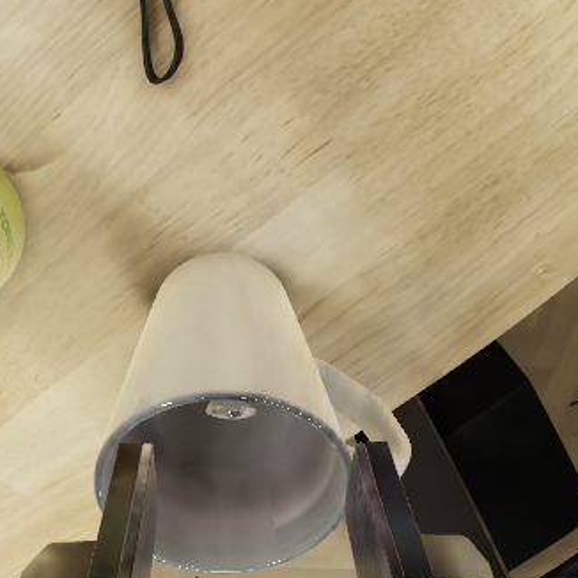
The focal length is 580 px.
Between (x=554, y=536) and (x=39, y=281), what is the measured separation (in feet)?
2.993

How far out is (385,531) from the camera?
0.094 metres

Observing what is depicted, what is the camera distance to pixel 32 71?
0.228m

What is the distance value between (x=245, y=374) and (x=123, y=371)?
0.152m

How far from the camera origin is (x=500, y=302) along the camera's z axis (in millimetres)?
307

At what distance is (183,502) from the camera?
0.214 m

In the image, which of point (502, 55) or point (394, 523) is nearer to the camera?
point (394, 523)

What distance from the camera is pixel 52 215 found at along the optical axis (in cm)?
25.8

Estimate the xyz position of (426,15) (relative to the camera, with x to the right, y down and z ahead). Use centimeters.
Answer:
(6.5, -12.4, 23.8)

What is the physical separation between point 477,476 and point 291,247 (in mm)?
607

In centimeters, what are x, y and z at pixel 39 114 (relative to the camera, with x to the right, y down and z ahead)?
(-11.2, -8.0, 23.6)

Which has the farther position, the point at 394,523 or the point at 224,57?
the point at 224,57

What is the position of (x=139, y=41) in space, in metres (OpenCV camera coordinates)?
(-0.064, -0.108, 0.229)

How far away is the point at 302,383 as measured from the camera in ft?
0.587

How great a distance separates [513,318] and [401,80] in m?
0.148

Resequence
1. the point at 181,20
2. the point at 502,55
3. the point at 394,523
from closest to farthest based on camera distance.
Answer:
the point at 394,523 < the point at 181,20 < the point at 502,55

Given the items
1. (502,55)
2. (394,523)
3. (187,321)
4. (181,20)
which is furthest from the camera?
(502,55)

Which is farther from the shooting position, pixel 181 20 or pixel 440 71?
pixel 440 71

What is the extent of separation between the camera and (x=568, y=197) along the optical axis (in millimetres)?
285

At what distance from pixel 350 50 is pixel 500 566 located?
453 millimetres

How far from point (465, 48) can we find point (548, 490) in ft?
2.465

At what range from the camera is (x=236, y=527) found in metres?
0.209

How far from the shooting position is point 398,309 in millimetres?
301
